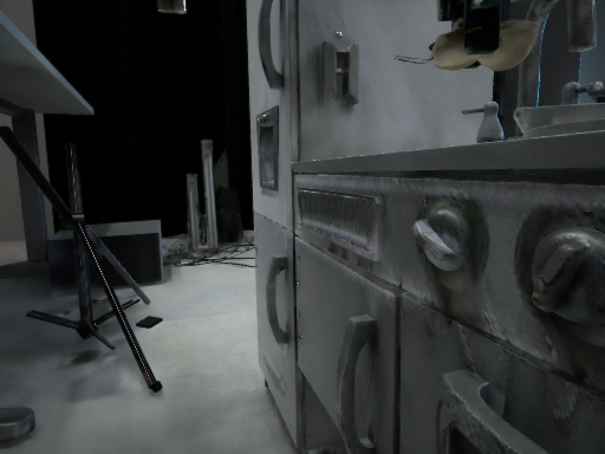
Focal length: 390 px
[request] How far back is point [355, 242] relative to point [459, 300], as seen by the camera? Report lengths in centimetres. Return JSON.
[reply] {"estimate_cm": 10.6}
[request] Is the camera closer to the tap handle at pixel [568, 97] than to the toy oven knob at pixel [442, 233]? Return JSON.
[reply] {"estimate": false}
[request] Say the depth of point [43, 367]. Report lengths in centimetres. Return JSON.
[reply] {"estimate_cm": 86.5}
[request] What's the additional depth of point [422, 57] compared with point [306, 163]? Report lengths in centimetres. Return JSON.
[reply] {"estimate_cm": 9.1}
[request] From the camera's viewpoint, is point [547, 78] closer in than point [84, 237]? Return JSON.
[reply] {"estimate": false}
